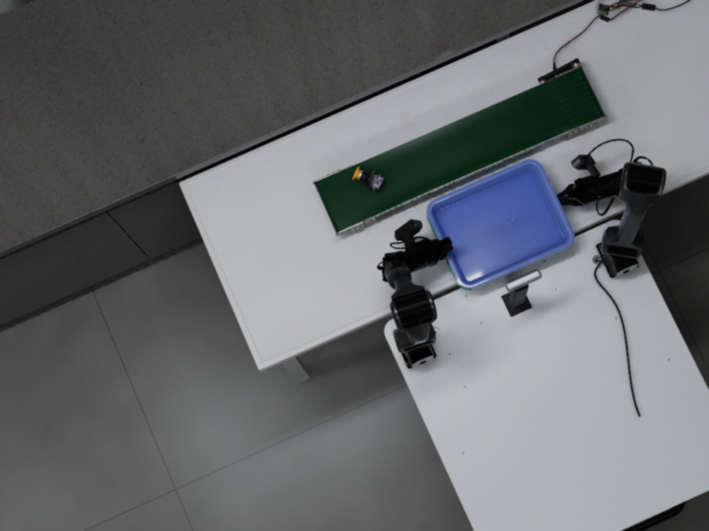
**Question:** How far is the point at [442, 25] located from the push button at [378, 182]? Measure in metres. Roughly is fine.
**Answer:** 0.5 m

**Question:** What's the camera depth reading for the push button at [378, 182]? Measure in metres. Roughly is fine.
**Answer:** 4.0 m

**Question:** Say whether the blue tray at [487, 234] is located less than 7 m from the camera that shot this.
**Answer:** yes

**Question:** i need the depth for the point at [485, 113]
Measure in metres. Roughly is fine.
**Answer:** 4.0 m

